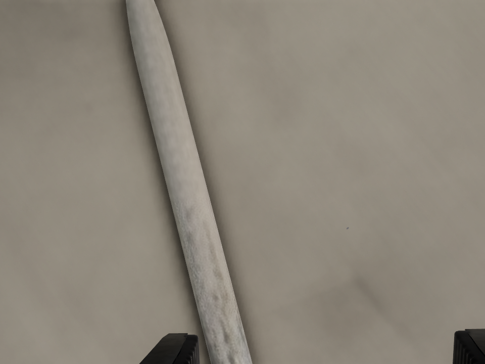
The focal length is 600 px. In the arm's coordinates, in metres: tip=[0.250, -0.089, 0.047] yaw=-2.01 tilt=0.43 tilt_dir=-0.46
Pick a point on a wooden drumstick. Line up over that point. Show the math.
Wooden drumstick: pixel (142, 14)
Spot straight below the gripper: (315, 319)
Gap right in the image ≈ -0.063 m
Gap up in the image ≈ 0.116 m
Image right, in the arm's axes = (cos(yaw), sin(yaw)) = (cos(-2.01), sin(-2.01)) = (-0.425, -0.905)
Image up, in the arm's axes = (-sin(yaw), cos(yaw)) = (0.905, -0.425)
Move = gap right × image right + gap up × image up = -0.063 × (-0.425, -0.905) + 0.116 × (0.905, -0.425) = (0.132, 0.008) m
New position = tip + move = (0.250, -0.089) + (0.132, 0.008) = (0.382, -0.081) m
Length of the move = √(0.132² + 0.008²) = 0.132 m
Lined up before moving (within 0.02 m)? 0.132 ≥ 0.02, so no
